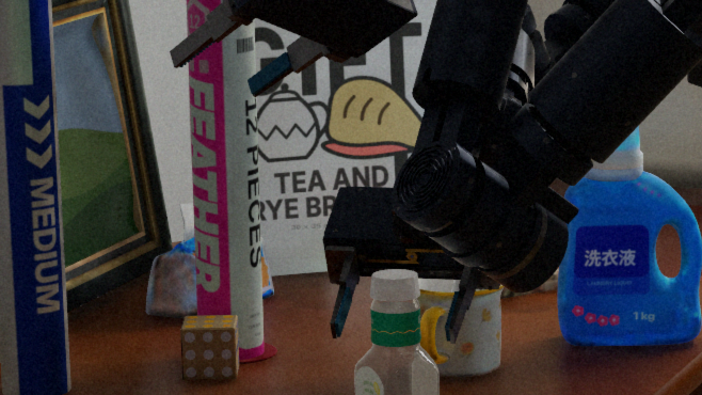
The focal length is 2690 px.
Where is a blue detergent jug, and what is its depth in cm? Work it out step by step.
Pixel: (594, 289)
Edges: (629, 168), (629, 345)
Size in pixels = 345 - 168 = 177 px
True size: about 18.6 cm
Depth = focal length * true size / size in pixels = 2690 * 18.6 / 177 = 282.7 cm
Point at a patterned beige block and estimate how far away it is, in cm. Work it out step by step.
Pixel: (206, 357)
Edges: (181, 348), (238, 347)
Size in pixels = sqrt((238 - 181)^2 + (348 - 347)^2) = 57 px
True size: about 5.9 cm
Depth = focal length * true size / size in pixels = 2690 * 5.9 / 57 = 278.4 cm
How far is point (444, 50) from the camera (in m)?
2.16
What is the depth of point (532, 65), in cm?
262.0
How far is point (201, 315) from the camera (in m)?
2.79
